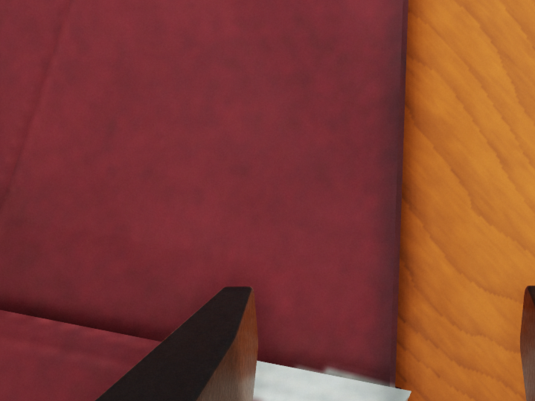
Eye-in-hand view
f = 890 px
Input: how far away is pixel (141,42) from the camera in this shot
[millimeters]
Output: 157
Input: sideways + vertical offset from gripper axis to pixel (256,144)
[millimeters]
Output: 23 to the left; 3 up
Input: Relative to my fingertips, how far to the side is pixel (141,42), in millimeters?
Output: 43 to the left
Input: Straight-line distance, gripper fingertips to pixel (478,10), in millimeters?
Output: 80
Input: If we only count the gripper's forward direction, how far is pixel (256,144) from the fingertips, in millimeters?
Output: 48
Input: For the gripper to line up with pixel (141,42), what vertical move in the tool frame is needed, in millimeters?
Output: 18 up
